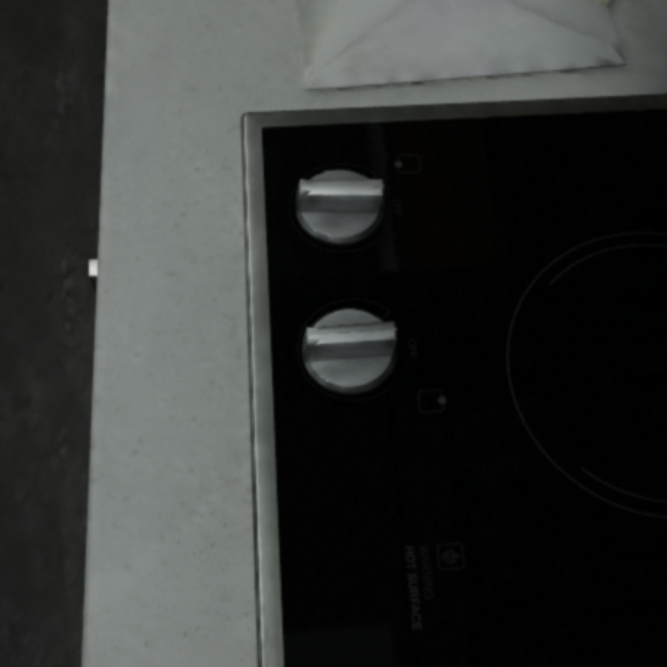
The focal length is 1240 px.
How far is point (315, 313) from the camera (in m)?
0.556
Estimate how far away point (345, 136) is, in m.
0.609
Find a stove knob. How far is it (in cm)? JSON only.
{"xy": [325, 204], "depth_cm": 57.2}
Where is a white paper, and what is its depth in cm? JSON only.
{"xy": [431, 37], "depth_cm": 64.5}
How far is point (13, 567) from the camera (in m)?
1.356
